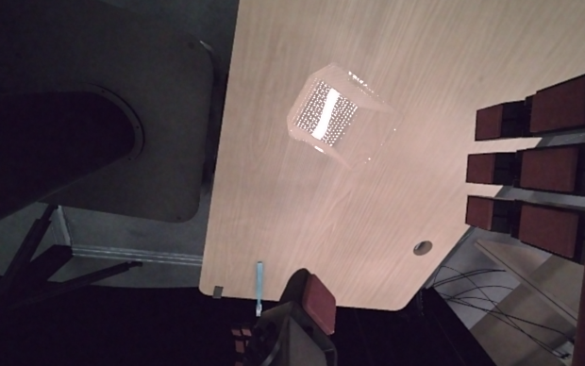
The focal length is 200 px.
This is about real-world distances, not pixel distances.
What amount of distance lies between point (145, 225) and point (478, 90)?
1.423m

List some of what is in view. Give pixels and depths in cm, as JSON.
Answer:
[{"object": "light blue toothbrush", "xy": [258, 289], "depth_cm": 49.8}, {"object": "clear plastic cup", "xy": [343, 113], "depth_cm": 33.2}]

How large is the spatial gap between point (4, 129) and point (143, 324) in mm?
1283

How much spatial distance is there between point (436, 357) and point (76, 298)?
2032mm

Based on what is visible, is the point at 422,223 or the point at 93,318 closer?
the point at 422,223

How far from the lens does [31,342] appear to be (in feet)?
3.170

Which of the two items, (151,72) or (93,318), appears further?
(93,318)

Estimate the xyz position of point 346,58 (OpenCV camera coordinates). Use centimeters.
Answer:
(8.3, -18.7, 29.8)

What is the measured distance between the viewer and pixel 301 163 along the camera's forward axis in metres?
0.367

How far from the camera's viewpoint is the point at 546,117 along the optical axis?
116 millimetres

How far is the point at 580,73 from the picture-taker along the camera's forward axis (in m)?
0.341

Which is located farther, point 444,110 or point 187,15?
point 187,15

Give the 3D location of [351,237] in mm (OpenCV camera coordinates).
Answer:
(139, 126, 461)

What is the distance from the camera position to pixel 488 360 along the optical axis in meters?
0.972

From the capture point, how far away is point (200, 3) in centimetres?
72.4

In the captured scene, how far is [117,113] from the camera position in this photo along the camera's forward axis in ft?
1.533

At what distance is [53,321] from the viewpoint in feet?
3.469

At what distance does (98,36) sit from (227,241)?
0.515 metres
